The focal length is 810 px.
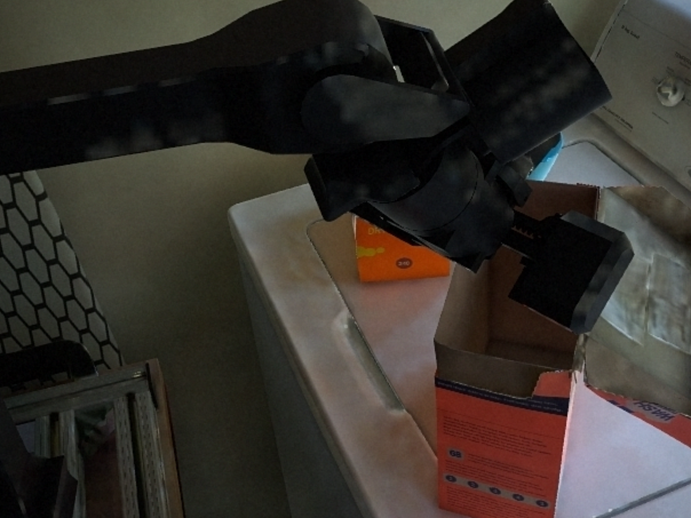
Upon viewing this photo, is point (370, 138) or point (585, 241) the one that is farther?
point (585, 241)

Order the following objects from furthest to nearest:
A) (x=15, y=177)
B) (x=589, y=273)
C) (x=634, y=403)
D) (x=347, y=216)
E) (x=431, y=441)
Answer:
1. (x=347, y=216)
2. (x=15, y=177)
3. (x=431, y=441)
4. (x=634, y=403)
5. (x=589, y=273)

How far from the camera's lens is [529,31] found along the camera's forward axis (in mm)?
373

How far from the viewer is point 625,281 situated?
2.162 ft

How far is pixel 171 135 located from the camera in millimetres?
374

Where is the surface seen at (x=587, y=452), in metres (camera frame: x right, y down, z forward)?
(0.227, 0.181, 0.771)

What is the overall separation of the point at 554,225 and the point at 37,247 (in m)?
0.77

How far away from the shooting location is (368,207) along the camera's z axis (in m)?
0.53

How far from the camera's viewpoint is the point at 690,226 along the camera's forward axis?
726 mm

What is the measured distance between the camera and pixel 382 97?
1.160 ft

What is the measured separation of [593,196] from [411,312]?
27.4 centimetres

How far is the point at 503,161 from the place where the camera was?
1.313ft

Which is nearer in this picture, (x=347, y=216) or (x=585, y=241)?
(x=585, y=241)

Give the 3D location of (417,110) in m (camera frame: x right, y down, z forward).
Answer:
(0.032, -0.066, 0.360)

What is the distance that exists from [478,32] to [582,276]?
5.86 inches

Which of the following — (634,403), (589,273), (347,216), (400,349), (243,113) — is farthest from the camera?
(347,216)

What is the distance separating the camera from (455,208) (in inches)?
16.78

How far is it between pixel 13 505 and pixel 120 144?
0.968 feet

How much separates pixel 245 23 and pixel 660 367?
0.41 m

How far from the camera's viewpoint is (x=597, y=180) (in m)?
1.09

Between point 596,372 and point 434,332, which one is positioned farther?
point 434,332

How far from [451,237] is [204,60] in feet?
0.54

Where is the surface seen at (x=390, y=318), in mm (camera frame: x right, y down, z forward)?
(51, 67, 923)
